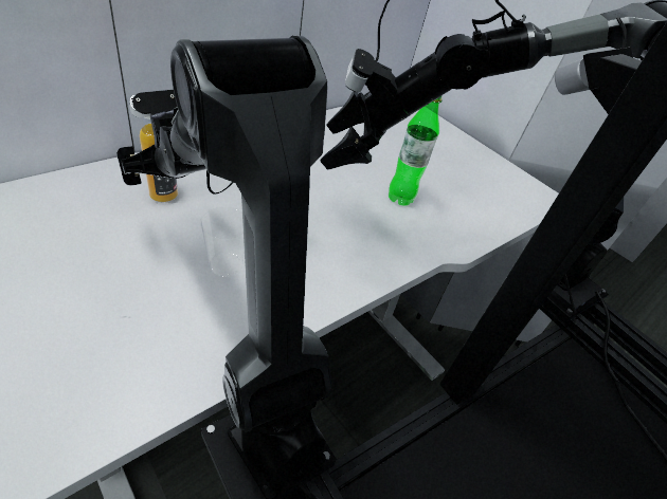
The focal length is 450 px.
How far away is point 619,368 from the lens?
73.9 cm

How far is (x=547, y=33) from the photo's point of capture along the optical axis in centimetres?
58.1

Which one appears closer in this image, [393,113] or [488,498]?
[488,498]

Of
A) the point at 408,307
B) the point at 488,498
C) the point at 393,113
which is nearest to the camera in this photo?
the point at 488,498

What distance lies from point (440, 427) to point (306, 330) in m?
0.309

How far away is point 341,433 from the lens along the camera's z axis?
53.51 inches

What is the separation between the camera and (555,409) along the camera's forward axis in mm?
683

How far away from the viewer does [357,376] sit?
4.939ft

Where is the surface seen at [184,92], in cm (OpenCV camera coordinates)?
(-10.0, -10.6, 30.4)

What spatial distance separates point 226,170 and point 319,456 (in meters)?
0.344

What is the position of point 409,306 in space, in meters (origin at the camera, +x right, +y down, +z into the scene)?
(0.294, 0.220, 1.762)

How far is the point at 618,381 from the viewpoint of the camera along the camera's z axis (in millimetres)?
717

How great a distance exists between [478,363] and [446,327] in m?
1.145

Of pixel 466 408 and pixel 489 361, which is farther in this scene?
pixel 466 408

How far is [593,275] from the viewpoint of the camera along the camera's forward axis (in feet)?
6.745

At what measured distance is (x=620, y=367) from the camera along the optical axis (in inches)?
29.03

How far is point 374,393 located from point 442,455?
34.90 inches
